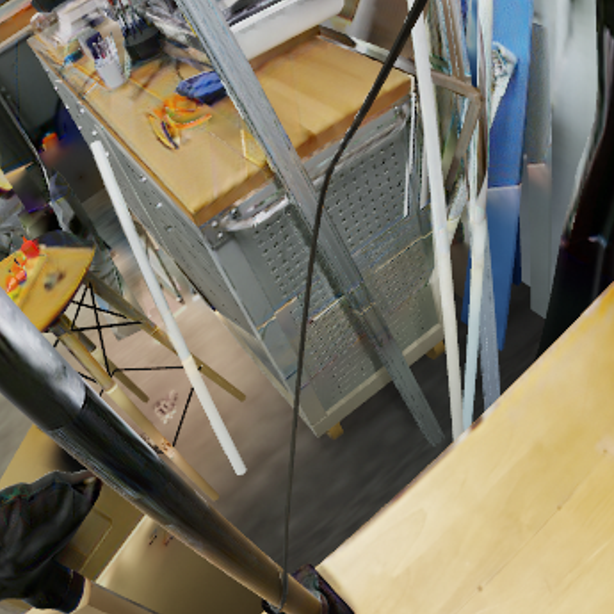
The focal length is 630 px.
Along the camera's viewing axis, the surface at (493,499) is 678mm out.
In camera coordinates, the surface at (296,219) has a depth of 1199mm.
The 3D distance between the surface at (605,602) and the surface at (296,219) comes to 867mm.
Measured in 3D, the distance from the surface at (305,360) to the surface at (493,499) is 805mm.
